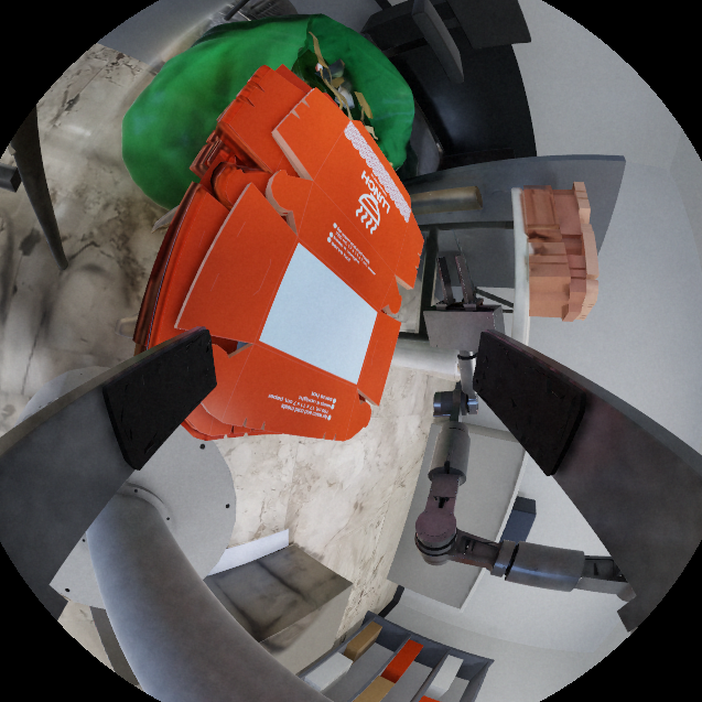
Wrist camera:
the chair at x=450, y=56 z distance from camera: 26.6 in.
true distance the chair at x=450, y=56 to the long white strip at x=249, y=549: 91.1 in.
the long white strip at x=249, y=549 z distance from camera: 33.4 in.
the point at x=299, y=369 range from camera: 11.0 in.
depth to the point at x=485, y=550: 13.0 in.
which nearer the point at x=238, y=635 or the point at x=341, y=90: The point at x=238, y=635.
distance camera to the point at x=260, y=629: 20.0 in.
